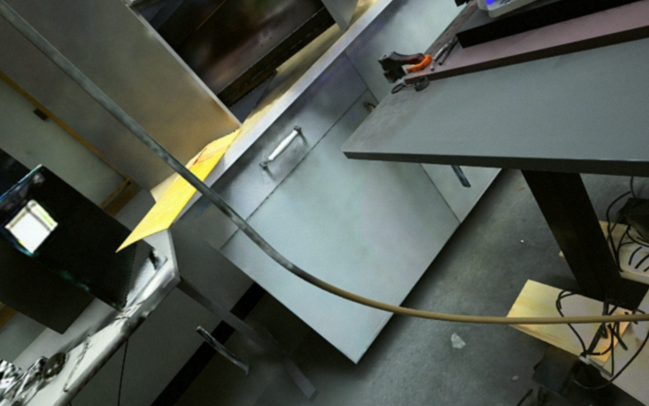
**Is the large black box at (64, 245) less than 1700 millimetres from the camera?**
yes

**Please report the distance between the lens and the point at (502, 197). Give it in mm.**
1416

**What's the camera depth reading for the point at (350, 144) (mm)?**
568

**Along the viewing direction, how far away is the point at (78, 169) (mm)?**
1482

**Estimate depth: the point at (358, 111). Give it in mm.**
1010

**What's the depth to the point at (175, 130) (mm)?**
977

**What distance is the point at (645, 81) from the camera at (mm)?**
292

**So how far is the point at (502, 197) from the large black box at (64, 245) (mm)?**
1461

